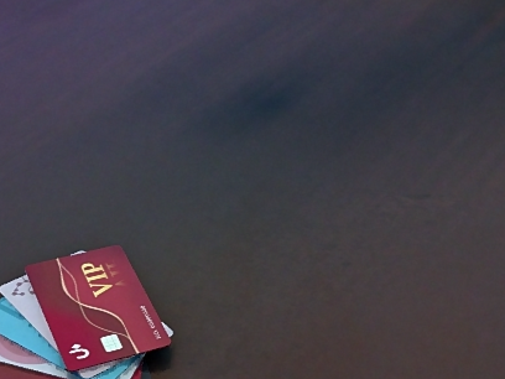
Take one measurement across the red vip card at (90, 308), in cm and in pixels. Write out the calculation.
Real size ≈ 5.5 cm
Endpoints: (48, 326), (142, 287)
Size in pixels = √((142 - 48)² + (326 - 287)²) = 102 px
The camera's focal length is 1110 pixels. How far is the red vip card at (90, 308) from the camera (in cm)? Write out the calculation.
Distance = focal length · real size / size in pixels = 1110 · 5.5 / 102 = 59.9 cm
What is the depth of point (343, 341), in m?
0.587
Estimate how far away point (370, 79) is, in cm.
79.5
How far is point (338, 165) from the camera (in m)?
0.711
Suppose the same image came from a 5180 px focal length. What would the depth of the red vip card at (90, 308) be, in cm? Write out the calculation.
Distance = focal length · real size / size in pixels = 5180 · 5.5 / 102 = 279.3 cm
